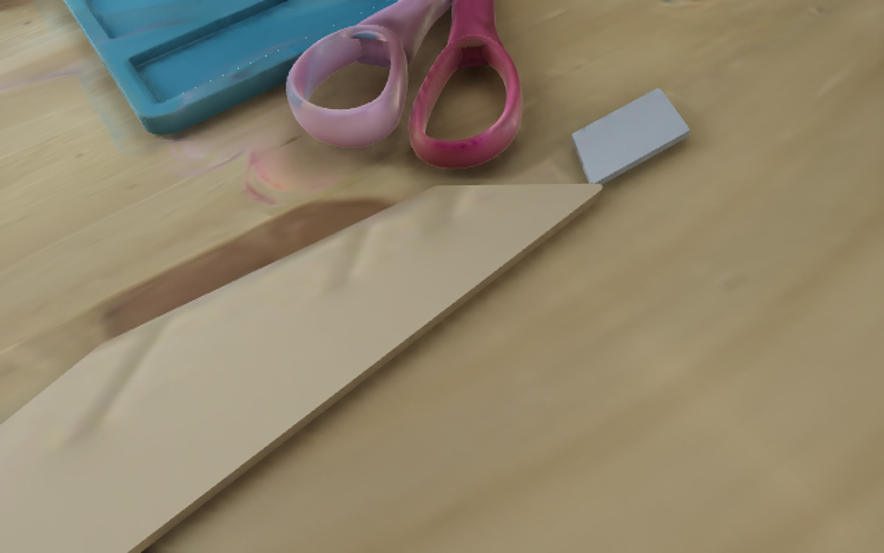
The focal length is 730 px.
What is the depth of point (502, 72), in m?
0.155
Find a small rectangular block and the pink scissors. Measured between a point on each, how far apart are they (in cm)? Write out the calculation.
Small rectangular block: at (654, 114), depth ≈ 14.3 cm
Pink scissors: at (397, 35), depth ≈ 16.0 cm
Gap across the image ≈ 5.6 cm
Depth gap = 16.0 - 14.3 = 1.7 cm
Total distance = sqrt(gap across the image^2 + depth gap^2) = sqrt(5.6^2 + 1.7^2) = 5.9 cm
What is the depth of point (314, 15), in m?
0.187
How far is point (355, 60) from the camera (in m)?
0.168
